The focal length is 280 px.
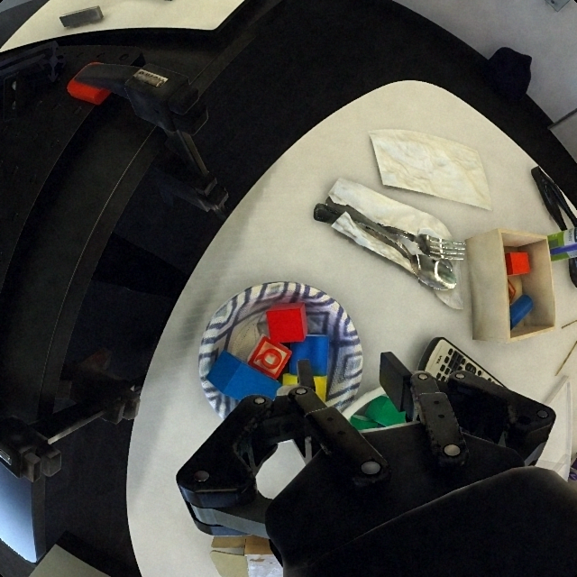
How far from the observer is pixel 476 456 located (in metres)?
0.063

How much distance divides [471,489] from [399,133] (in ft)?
1.302

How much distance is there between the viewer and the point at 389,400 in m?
0.250

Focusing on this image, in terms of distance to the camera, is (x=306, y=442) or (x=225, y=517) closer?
(x=225, y=517)

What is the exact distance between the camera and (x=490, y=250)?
273mm

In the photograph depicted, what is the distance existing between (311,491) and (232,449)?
0.097ft

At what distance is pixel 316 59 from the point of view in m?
1.160

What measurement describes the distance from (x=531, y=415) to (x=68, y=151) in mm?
262

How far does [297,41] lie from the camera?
3.812 feet

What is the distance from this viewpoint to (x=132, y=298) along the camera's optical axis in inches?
37.52

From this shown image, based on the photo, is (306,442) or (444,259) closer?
(306,442)

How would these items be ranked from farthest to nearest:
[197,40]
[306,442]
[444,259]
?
[444,259] → [197,40] → [306,442]

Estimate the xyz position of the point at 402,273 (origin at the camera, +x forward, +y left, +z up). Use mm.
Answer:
(303, -131, 17)

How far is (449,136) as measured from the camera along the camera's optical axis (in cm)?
33.6

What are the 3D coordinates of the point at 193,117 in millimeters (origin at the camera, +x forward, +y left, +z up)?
(109, 44, 80)

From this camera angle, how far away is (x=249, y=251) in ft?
0.927

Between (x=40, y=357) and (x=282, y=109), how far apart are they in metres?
1.313
